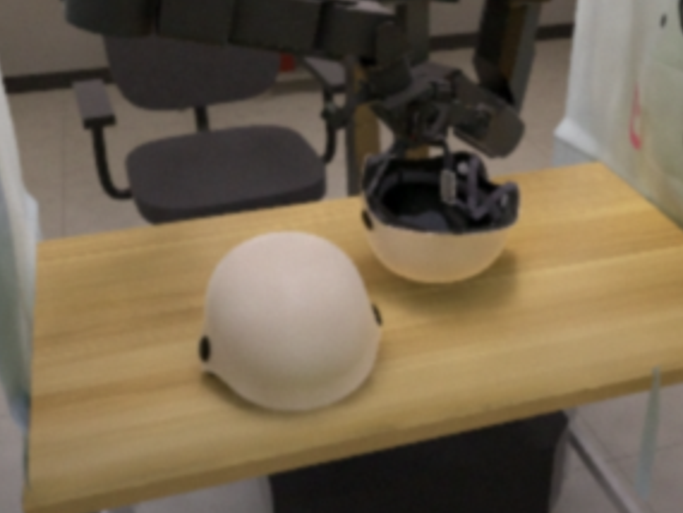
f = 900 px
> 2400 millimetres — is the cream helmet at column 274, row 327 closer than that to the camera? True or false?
True
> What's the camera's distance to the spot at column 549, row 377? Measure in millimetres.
1115 millimetres
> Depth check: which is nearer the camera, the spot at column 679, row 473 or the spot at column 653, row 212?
The spot at column 653, row 212
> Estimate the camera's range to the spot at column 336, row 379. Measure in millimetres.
1082 millimetres
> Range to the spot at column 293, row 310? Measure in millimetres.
1059 millimetres
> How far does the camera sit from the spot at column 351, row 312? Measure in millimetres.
1087 millimetres
